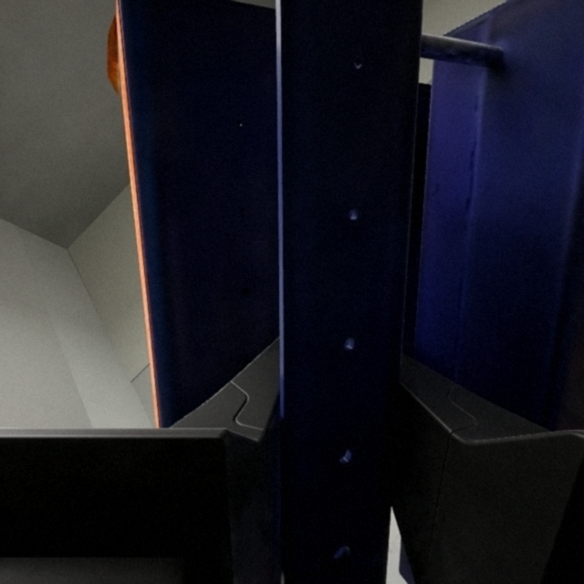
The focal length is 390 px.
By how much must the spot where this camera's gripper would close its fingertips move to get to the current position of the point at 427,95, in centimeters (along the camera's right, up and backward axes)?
(4.7, 9.7, -4.7)

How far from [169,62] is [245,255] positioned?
0.158 feet

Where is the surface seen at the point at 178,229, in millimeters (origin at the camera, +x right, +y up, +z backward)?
(-28, 16, -98)

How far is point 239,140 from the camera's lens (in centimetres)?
9.9

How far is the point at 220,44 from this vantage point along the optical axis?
9.3 cm

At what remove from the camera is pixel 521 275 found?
0.10 meters

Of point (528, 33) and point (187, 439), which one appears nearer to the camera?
point (187, 439)

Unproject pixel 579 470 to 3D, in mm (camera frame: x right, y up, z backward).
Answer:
(26, -16, -36)

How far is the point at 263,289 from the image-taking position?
0.11 m

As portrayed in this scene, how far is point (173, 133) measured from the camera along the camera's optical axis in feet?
0.30

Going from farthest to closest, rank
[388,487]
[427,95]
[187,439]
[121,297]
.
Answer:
1. [121,297]
2. [427,95]
3. [388,487]
4. [187,439]

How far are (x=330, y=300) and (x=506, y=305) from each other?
62 millimetres

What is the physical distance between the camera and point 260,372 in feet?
0.26

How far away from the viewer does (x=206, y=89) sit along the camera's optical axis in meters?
0.09

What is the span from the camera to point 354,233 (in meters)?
0.06

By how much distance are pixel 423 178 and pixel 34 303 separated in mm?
1787

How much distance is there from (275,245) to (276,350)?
0.03 m

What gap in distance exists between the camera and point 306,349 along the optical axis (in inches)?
2.48

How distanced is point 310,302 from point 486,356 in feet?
0.23

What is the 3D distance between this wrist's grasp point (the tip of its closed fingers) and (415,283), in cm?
8.1

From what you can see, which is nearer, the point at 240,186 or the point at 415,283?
the point at 240,186

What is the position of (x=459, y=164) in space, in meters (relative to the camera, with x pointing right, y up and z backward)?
(0.047, 0.036, -0.110)

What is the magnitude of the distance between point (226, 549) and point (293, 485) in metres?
0.03

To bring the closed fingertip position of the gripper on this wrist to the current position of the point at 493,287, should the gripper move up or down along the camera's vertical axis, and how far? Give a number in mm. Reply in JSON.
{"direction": "up", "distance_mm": 19}

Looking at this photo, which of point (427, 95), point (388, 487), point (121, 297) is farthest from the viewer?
point (121, 297)

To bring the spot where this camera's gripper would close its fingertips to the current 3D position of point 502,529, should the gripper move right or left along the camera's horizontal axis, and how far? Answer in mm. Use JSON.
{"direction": "right", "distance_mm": 17}

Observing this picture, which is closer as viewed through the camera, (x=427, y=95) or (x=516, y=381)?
(x=516, y=381)
